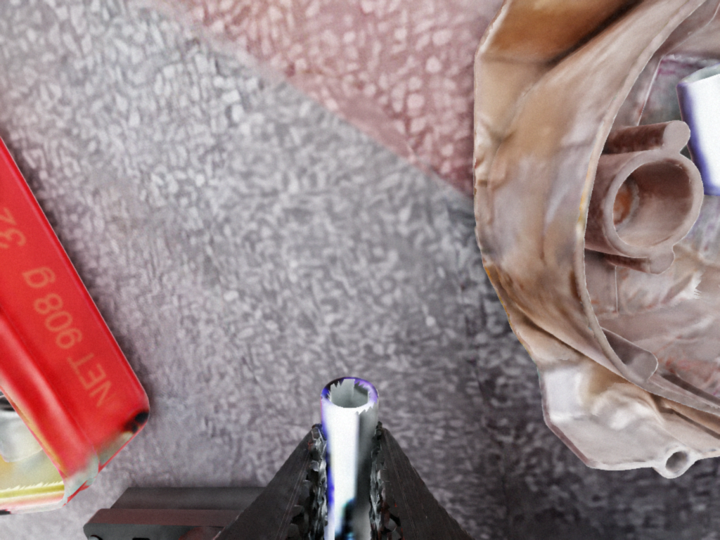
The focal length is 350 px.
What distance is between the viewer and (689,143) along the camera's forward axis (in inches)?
4.69

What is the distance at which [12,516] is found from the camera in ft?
0.97

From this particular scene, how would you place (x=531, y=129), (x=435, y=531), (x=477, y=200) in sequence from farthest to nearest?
(x=477, y=200)
(x=531, y=129)
(x=435, y=531)

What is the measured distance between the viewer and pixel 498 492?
0.662 ft

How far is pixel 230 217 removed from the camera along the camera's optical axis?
0.17m

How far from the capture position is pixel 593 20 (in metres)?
0.10

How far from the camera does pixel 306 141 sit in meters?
0.16

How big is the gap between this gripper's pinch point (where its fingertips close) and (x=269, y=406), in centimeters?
13.2

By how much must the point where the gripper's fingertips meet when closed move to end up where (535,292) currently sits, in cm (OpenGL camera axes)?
(5.9, 4.0, -1.8)

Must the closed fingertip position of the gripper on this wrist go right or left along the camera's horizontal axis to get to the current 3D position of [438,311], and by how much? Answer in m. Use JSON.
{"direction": "right", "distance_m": 0.042}

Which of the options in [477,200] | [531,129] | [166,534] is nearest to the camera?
[531,129]

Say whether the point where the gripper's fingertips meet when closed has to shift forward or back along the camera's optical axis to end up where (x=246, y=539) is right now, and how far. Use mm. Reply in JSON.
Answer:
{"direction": "back", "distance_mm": 46}

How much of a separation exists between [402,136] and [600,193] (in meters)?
0.08

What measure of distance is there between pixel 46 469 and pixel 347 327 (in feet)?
0.70

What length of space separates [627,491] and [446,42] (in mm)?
240

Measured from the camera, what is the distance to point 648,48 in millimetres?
76

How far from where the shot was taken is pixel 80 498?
27.2 cm

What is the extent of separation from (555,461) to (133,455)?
10.73 inches

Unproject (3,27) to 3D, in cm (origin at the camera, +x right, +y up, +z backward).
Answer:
(-16.8, 11.5, -16.4)

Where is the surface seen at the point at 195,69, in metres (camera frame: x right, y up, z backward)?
(-0.074, 0.090, -0.156)

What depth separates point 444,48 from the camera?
0.14 metres

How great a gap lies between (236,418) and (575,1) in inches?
9.73

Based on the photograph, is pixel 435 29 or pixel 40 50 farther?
pixel 40 50

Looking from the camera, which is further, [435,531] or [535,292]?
[535,292]

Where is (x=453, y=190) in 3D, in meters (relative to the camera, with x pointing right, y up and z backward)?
(0.041, 0.035, -0.153)

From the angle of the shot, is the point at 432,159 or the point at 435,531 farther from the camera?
the point at 432,159

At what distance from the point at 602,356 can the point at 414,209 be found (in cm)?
9.1
